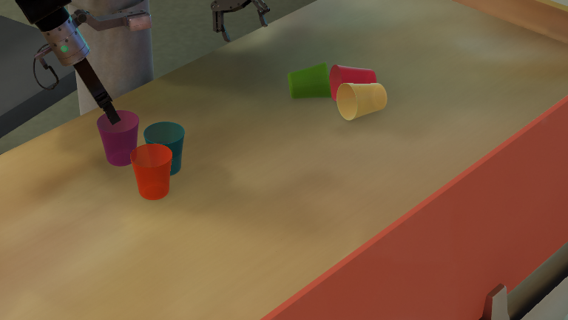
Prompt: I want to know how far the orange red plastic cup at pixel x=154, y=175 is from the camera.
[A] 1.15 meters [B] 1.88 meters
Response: [B] 1.88 meters

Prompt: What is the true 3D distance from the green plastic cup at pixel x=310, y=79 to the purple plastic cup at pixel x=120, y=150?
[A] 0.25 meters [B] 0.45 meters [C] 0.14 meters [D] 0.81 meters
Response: [B] 0.45 meters

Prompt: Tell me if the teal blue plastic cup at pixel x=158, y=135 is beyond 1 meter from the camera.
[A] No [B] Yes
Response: [B] Yes

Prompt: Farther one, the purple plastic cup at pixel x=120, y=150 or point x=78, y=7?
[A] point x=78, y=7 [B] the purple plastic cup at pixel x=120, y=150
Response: [A] point x=78, y=7

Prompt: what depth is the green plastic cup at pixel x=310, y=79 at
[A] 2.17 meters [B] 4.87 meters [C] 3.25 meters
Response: [A] 2.17 meters

